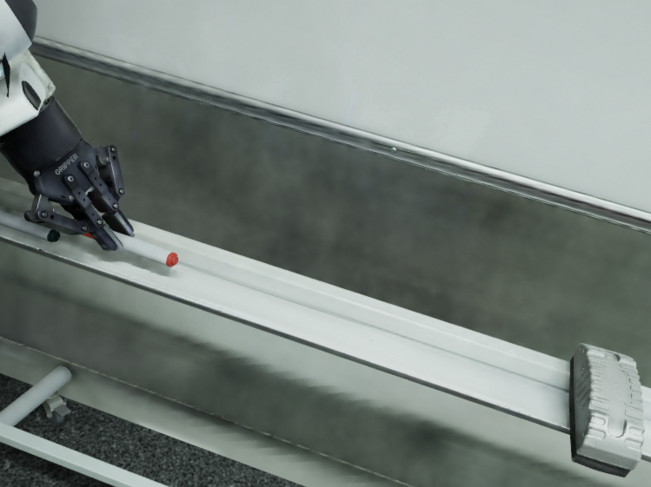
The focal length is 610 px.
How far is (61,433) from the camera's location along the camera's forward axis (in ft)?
4.372

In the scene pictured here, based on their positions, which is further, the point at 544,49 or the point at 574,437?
the point at 574,437

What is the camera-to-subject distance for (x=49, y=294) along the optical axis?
1301 millimetres

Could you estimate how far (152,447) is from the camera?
1.336 meters

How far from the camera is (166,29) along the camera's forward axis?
0.638 metres

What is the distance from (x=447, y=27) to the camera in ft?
1.807

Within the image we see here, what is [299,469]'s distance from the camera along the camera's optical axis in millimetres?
1285

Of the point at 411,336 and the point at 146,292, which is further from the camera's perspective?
the point at 146,292

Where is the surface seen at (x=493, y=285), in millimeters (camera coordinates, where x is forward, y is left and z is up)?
(972, -273, -68)

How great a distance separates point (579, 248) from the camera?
90.2 centimetres

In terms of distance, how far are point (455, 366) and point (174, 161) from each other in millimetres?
625

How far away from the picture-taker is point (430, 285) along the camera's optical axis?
1.009 m

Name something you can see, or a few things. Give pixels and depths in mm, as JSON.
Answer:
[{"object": "red capped marker", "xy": [162, 258], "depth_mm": 707}]

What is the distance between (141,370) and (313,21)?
3.116 feet

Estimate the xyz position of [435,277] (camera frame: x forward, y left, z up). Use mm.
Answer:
(1000, -183, -57)

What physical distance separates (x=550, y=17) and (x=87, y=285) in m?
1.033

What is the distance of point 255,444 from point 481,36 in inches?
39.78

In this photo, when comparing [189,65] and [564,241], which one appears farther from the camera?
[564,241]
